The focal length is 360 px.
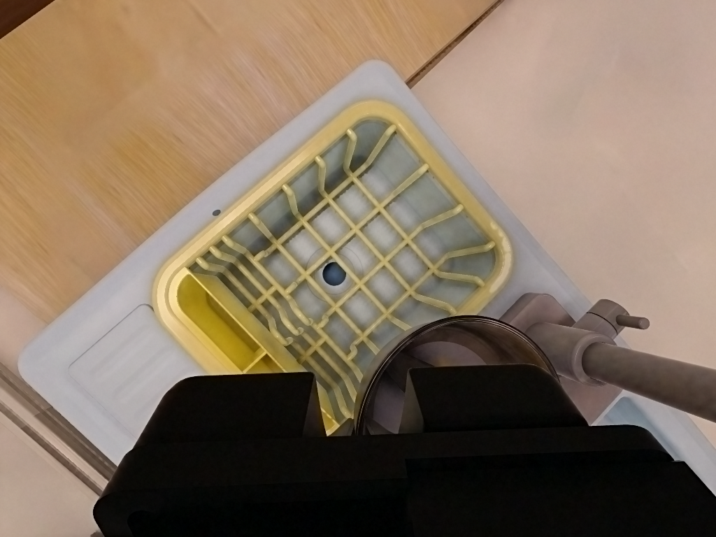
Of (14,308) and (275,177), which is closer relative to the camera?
(275,177)

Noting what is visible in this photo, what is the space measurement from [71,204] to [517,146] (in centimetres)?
38.8

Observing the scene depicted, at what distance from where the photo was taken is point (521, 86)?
0.354 m

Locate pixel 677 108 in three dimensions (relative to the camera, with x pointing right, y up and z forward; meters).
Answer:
(0.333, 0.167, 0.380)

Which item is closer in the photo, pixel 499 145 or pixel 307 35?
pixel 307 35

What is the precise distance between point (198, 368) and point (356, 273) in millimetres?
134

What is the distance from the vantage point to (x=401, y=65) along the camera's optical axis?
0.323 meters

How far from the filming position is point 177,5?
29.5 centimetres

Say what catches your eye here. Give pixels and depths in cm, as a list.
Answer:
- yellow dish rack [215,334]: 21.7 cm

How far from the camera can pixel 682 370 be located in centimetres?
13.7

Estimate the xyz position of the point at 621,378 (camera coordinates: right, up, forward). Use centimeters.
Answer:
(11.4, -4.8, 15.8)

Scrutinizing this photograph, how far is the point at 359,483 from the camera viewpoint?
35 mm

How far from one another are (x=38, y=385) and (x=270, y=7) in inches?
12.56

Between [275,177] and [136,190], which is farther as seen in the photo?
[136,190]

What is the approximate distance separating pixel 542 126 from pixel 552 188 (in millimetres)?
62

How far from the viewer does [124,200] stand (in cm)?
28.7

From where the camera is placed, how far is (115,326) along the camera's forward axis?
0.662ft

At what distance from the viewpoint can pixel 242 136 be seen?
301mm
